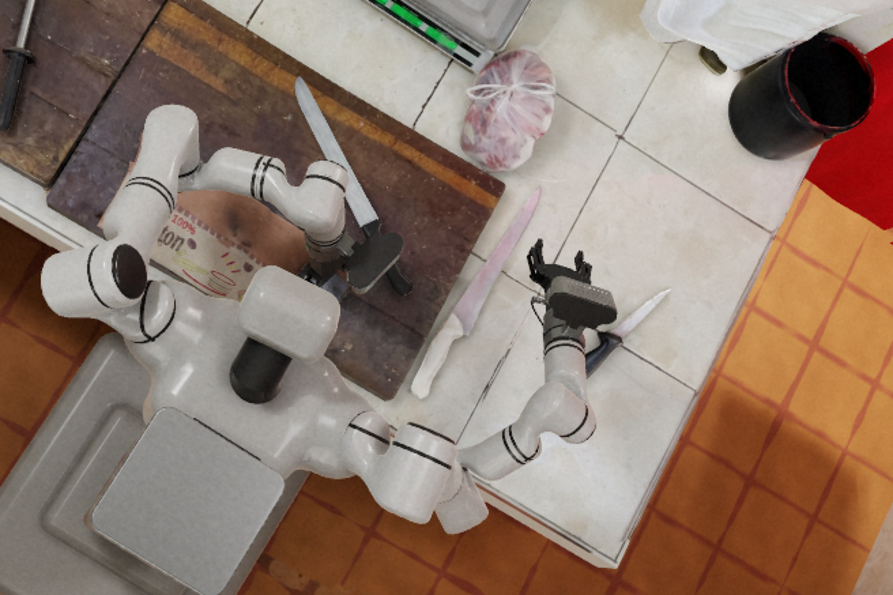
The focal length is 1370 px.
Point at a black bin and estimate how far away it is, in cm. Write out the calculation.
Position in the image: (802, 105)
Endpoints: (734, 134), (868, 62)
Apparent size = √((868 - 734)² + (134 - 62)²) = 152 px
Real size ≈ 24.6 cm
Distance from the camera = focal length × real size / apparent size = 1370 × 24.6 / 152 = 221.7 cm
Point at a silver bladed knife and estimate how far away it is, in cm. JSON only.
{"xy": [366, 223], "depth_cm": 217.3}
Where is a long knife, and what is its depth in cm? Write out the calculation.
Position in the image: (481, 287)
Endpoints: (412, 392), (534, 212)
Apparent size = √((534 - 412)² + (392 - 212)²) = 217 px
Real size ≈ 37.2 cm
Distance from the camera = focal length × real size / apparent size = 1370 × 37.2 / 217 = 234.9 cm
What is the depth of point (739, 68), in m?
2.30
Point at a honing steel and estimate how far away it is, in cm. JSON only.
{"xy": [10, 97], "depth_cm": 205.6}
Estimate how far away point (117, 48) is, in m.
2.14
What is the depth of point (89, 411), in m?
2.66
